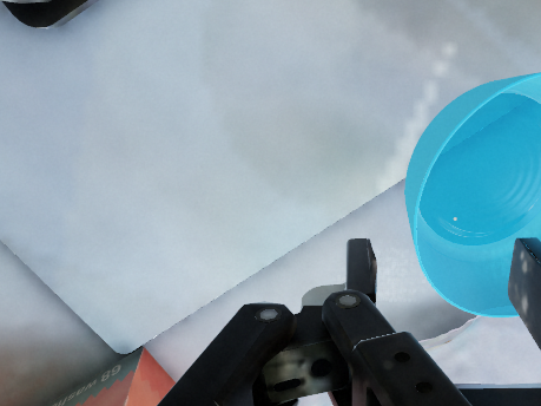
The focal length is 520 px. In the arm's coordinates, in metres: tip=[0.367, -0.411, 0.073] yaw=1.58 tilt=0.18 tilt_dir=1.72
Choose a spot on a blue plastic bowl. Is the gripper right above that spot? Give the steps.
Blue plastic bowl: pixel (499, 146)
Spot straight below the gripper: (367, 181)
Error right in the image ≈ 0.069 m
Error up in the image ≈ 0.015 m
Image right, in the arm's axes = (cos(yaw), sin(yaw)) = (cos(1.58), sin(1.58)) = (-0.009, 1.000)
Image up, in the arm's axes = (-sin(yaw), cos(yaw)) = (-1.000, -0.009)
Move = error right × image right + error up × image up = 0.069 × (-0.009, 1.000) + 0.015 × (-1.000, -0.009) = (-0.016, 0.069) m
New position = tip + move = (0.367, -0.411) + (-0.016, 0.069) = (0.351, -0.342) m
Length of the move = √((-0.016)² + 0.069²) = 0.071 m
Lined up (within 0.02 m)? 0.071 ≥ 0.02, so no
